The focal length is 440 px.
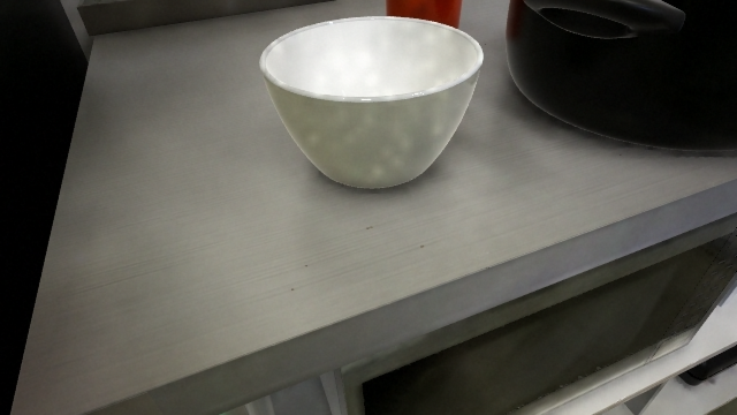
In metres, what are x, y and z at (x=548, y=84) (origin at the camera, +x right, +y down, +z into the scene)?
(0.131, -0.089, 0.318)

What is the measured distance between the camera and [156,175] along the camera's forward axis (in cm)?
30.1

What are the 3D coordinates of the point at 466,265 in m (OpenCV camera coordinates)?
(0.051, 0.030, 0.228)

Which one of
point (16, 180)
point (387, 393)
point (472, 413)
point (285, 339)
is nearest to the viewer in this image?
point (285, 339)

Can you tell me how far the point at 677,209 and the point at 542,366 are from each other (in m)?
0.254

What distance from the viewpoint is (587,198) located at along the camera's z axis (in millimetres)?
267

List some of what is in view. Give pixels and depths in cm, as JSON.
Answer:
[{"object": "white bowl", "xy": [347, 110], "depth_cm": 21.6}]

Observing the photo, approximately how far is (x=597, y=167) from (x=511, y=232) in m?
0.094

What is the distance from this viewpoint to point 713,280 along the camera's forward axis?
51.5 centimetres

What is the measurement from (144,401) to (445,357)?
0.803 feet

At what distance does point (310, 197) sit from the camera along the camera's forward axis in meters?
0.277

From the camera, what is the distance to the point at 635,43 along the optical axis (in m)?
0.261

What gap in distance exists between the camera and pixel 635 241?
0.903 ft

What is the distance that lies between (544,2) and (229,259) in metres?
0.212

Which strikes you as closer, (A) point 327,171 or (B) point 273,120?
(A) point 327,171

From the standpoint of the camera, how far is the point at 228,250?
0.243 meters

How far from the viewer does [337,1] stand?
0.621m

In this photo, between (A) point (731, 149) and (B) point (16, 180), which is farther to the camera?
(B) point (16, 180)
